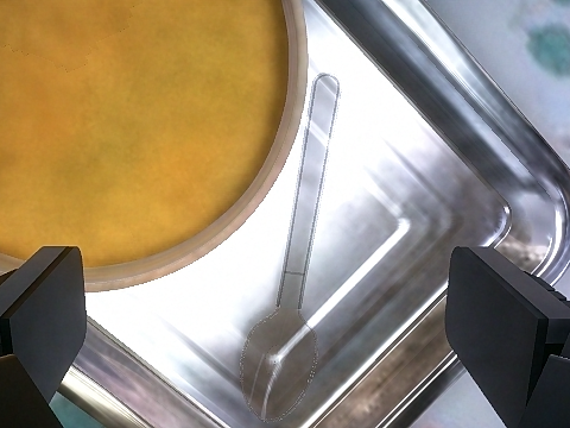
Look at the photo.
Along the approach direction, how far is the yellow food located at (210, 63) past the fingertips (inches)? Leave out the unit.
1.6

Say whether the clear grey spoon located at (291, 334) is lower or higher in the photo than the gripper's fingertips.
Lower

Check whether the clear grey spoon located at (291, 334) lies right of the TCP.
Yep

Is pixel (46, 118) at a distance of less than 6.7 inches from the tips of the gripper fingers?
Yep

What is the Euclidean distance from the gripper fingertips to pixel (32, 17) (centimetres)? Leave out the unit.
9.1

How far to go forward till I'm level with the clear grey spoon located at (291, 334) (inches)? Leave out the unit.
3.3

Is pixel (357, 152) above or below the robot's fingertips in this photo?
Above

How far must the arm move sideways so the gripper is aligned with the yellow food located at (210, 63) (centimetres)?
left by 1.4

